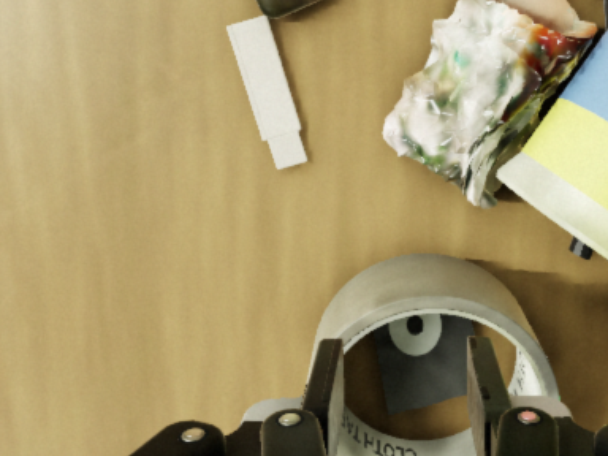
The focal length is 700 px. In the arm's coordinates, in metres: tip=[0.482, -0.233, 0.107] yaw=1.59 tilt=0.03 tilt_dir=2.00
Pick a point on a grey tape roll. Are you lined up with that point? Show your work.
Grey tape roll: pixel (431, 284)
Where the gripper would land: (400, 314)
Offset right in the picture ≈ 0.011 m
Offset up in the picture ≈ 0.006 m
Picture right, in the arm's axes = (cos(yaw), sin(yaw)) = (cos(1.59), sin(1.59)) = (-0.019, 1.000)
Picture up, in the arm's axes = (-sin(yaw), cos(yaw)) = (-1.000, -0.019)
Move = offset right · picture right + offset up · picture up = 0.011 · (-0.019, 1.000) + 0.006 · (-1.000, -0.019) = (-0.006, 0.011) m
Target = tip + move = (0.482, -0.233) + (-0.006, 0.011) = (0.476, -0.222) m
Distance to move = √((-0.006)² + 0.011²) = 0.013 m
Lined up (within 0.02 m)? 0.013 < 0.02, so yes
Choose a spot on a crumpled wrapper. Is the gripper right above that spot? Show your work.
Crumpled wrapper: pixel (464, 140)
Where the gripper would land: (400, 314)
Offset right in the picture ≈ 0.024 m
Offset up in the picture ≈ 0.055 m
Picture right, in the arm's axes = (cos(yaw), sin(yaw)) = (cos(1.59), sin(1.59)) = (-0.019, 1.000)
Picture up, in the arm's axes = (-sin(yaw), cos(yaw)) = (-1.000, -0.019)
Move = offset right · picture right + offset up · picture up = 0.024 · (-0.019, 1.000) + 0.055 · (-1.000, -0.019) = (-0.055, 0.023) m
Target = tip + move = (0.482, -0.233) + (-0.055, 0.023) = (0.427, -0.210) m
Distance to move = √((-0.055)² + 0.023²) = 0.060 m
Lined up (within 0.02 m)? 0.060 ≥ 0.02, so no
